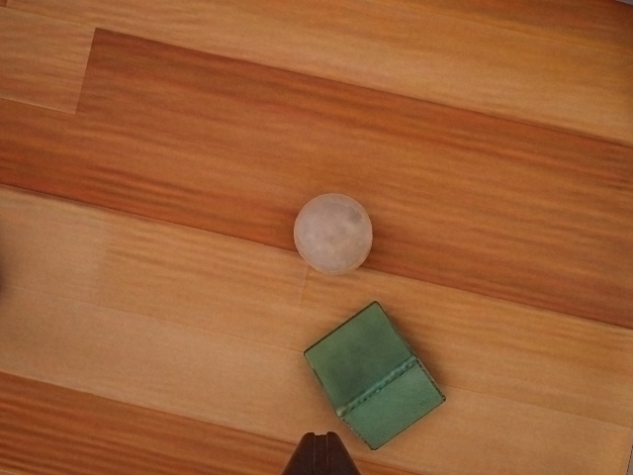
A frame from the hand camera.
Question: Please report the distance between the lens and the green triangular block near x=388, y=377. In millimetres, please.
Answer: 215

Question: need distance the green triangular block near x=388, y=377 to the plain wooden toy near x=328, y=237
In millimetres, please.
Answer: 60

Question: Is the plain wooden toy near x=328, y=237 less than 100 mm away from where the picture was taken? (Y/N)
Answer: N

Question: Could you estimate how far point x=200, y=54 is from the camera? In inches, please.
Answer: 9.5

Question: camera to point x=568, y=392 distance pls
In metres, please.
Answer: 0.232

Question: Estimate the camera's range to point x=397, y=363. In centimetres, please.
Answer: 21.6

